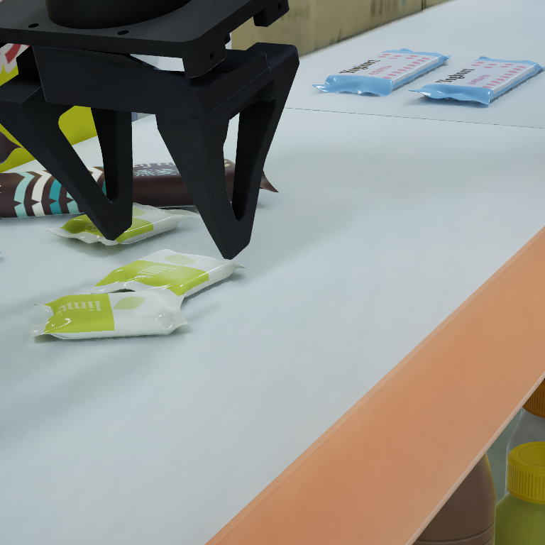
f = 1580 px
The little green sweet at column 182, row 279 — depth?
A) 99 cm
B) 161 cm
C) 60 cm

C

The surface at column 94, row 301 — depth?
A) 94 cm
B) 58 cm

B

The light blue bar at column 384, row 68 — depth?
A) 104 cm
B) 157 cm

A

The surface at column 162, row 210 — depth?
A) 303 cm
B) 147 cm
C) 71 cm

C

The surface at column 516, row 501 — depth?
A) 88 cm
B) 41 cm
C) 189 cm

A

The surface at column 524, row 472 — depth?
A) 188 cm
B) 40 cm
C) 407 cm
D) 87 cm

D

